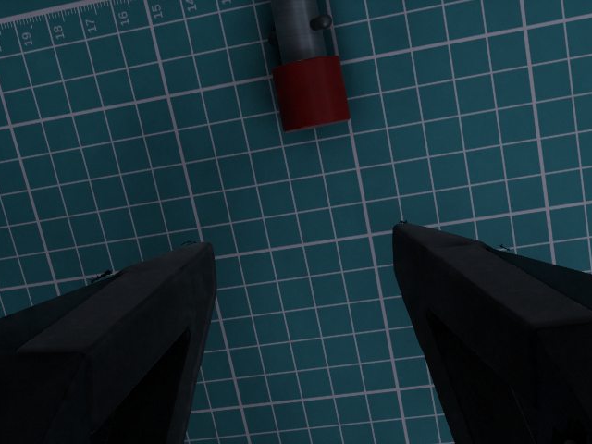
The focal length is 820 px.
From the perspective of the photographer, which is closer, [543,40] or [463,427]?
[463,427]

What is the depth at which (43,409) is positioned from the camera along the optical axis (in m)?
0.087

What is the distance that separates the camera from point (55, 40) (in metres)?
0.236

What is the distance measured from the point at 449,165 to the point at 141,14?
96mm

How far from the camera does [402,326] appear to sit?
246mm

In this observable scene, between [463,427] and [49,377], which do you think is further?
[463,427]

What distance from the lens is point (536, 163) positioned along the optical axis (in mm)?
227

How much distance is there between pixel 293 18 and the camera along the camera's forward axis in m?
0.212

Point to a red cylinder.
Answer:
(318, 91)

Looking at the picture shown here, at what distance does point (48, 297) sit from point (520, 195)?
14.7 centimetres

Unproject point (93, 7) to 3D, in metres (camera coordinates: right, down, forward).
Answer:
(-0.057, -0.060, 0.231)

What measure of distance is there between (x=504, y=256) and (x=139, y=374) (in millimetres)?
60

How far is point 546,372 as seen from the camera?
0.304ft

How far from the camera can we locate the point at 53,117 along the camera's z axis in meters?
0.242

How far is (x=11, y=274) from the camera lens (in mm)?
259

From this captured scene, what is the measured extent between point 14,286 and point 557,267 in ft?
0.619

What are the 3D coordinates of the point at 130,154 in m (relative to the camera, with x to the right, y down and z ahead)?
(-0.049, -0.020, 0.242)

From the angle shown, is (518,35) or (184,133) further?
(184,133)
